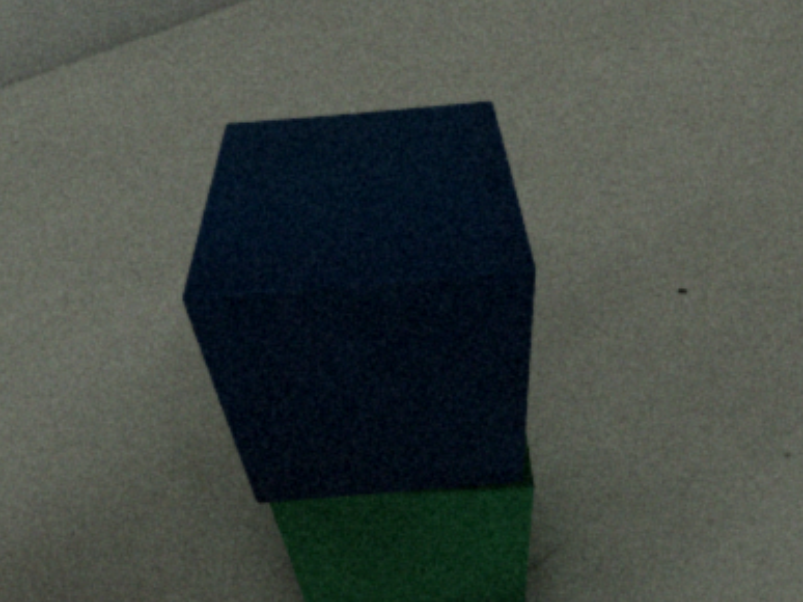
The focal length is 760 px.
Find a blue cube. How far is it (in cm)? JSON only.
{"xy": [401, 254], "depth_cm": 11.0}
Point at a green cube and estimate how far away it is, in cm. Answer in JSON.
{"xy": [405, 576], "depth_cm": 16.3}
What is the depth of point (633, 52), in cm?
37.8
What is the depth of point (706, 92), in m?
0.34
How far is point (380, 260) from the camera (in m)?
0.11
